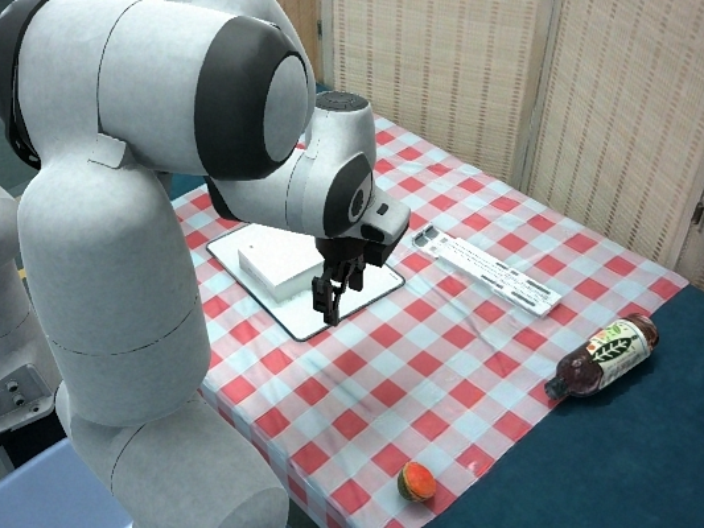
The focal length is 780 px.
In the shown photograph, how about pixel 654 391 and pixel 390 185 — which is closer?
pixel 654 391

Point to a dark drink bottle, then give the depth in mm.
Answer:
(613, 341), 1138 mm

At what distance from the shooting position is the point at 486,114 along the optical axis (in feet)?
5.740

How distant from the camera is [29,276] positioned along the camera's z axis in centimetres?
48.1

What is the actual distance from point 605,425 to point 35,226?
890mm

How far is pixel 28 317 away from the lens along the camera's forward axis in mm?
1069

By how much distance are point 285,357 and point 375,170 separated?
0.518m

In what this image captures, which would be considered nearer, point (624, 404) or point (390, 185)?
point (624, 404)

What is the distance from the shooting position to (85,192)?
0.455 m

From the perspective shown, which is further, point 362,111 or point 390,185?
point 390,185

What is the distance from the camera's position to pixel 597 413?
1.126m

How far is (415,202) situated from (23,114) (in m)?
1.059

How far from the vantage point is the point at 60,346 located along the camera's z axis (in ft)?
1.662

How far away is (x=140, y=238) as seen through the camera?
46.6 cm

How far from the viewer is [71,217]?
44.9 cm

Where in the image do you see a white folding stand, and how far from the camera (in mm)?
(530, 289), 1296 mm

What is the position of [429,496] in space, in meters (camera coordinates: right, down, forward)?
(0.100, 0.298, 0.997)

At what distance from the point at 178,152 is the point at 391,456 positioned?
0.705 metres

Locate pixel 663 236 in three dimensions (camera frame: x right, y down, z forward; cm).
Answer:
(55.3, -4.8, 139.5)
